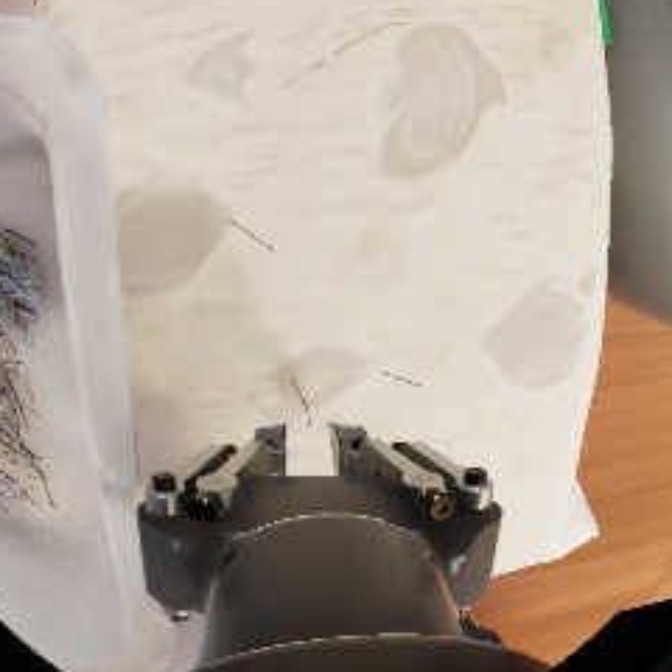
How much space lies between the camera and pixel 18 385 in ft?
0.730

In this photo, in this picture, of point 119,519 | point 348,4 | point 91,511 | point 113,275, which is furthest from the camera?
point 91,511

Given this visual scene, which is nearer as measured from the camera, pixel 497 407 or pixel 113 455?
pixel 113 455

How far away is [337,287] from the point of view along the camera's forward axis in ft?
0.741

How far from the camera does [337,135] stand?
0.206m

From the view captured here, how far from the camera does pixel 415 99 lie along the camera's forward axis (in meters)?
0.203

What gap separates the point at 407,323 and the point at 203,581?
0.523 feet

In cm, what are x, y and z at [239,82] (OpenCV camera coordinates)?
(-3.9, -10.7, 19.5)

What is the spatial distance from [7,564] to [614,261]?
451 millimetres

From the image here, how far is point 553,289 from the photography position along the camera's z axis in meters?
0.236

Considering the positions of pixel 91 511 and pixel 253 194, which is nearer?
pixel 253 194

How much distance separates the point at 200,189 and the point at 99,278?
0.291ft

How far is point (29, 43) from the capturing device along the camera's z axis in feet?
0.362

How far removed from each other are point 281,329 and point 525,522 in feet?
0.611

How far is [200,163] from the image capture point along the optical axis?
0.204m

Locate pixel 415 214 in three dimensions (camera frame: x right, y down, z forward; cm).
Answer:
(3.5, -5.3, 21.9)

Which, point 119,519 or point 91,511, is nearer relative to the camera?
point 119,519

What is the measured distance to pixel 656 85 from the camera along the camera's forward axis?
25.6 cm

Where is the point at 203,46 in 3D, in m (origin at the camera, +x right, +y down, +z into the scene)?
(-0.054, -0.123, 0.188)

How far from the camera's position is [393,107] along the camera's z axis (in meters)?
0.204

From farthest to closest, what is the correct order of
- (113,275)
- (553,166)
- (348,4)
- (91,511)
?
1. (91,511)
2. (553,166)
3. (348,4)
4. (113,275)

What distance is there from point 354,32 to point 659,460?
0.747 m

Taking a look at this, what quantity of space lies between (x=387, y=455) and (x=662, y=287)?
0.992ft
